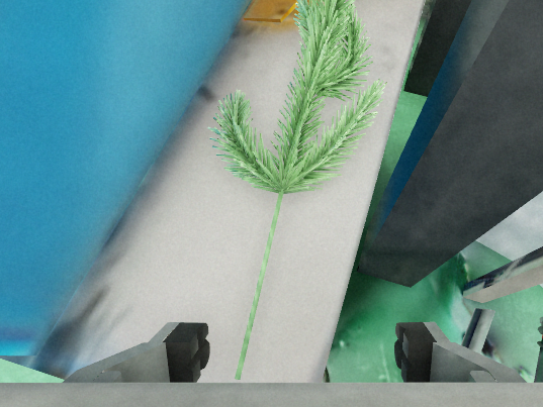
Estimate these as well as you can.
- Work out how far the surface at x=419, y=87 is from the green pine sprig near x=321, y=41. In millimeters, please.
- 958 mm
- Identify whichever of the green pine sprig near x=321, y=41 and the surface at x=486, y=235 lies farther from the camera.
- the surface at x=486, y=235
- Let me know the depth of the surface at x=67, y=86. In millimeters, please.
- 144 mm
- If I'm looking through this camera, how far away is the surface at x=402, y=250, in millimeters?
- 550 mm
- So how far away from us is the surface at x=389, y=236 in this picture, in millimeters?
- 522 mm
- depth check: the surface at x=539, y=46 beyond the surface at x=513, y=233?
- no
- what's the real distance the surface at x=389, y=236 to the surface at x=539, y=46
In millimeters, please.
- 362 mm
